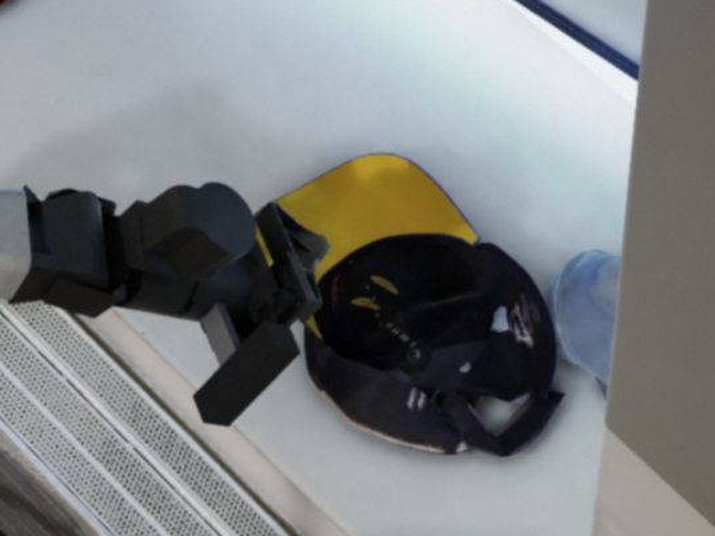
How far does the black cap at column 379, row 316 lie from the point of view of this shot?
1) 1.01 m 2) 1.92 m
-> 2
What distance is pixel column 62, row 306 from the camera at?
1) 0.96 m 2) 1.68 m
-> 2
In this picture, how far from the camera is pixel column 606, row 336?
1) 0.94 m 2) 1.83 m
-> 2
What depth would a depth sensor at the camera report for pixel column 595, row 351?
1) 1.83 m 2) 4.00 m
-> 1
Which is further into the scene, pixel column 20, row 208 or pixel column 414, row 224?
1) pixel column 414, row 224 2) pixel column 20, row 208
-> 1
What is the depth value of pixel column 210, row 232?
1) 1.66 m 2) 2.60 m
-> 1
